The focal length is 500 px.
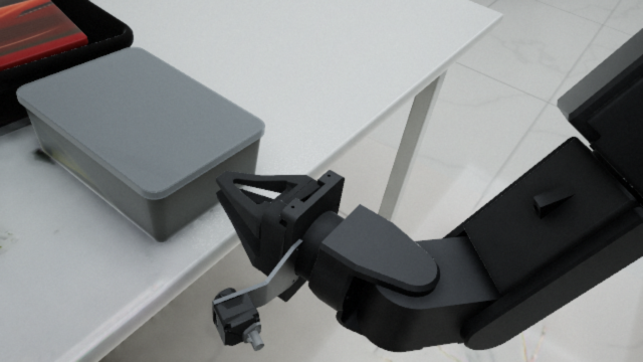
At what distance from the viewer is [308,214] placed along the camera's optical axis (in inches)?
14.12

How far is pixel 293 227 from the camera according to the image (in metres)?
0.35

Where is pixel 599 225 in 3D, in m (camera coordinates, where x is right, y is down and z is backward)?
(0.168, 0.027, -0.300)

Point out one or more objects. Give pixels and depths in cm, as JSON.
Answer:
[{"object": "grey lidded box", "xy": [199, 131], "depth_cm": 46.2}]

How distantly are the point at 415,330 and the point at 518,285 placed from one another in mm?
76

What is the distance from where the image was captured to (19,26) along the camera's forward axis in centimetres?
56.0

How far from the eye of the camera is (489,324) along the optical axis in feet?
1.11

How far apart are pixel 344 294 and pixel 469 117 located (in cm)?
179.6

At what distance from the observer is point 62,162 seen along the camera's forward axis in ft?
1.63

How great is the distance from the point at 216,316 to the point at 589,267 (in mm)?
245

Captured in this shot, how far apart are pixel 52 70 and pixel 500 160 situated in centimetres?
161.4

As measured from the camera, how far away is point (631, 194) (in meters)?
0.30

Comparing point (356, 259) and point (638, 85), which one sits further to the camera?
point (356, 259)

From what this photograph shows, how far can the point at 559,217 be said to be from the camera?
1.046 feet

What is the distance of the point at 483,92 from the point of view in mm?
2182

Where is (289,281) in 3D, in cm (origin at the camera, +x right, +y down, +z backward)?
(-2.4, 7.7, -38.3)

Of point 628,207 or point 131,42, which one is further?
point 131,42

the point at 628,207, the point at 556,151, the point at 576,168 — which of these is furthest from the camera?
the point at 556,151
